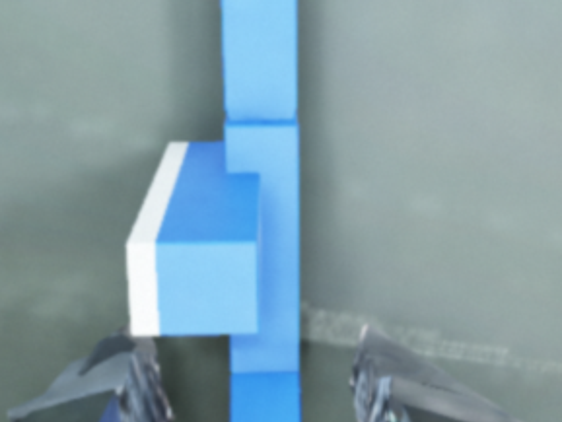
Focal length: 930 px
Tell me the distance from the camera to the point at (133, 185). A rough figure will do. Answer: It's roughly 18 cm from the lens.
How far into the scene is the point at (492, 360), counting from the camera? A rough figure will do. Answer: Looks like 19 cm.
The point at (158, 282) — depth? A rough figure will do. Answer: About 12 cm from the camera.
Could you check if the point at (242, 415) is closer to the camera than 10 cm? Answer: nope
